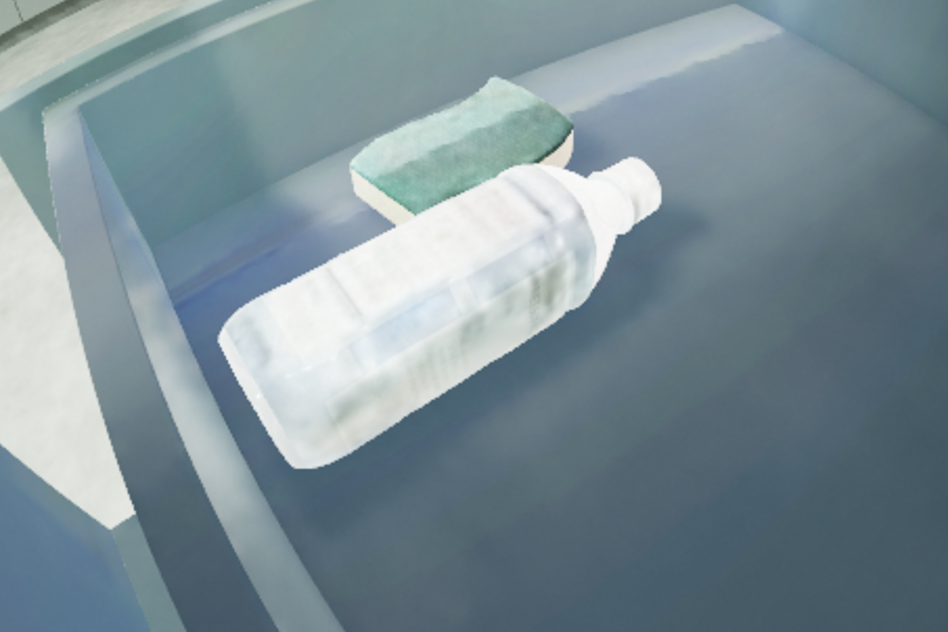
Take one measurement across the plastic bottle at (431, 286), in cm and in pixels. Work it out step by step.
Real size ~ 6.5 cm
Edge pixels: (397, 226), (479, 368)
Size in the image = sqrt((479 - 397)**2 + (368 - 226)**2) = 164 px
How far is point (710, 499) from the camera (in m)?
0.243
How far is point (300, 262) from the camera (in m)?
0.312
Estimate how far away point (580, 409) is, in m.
0.267
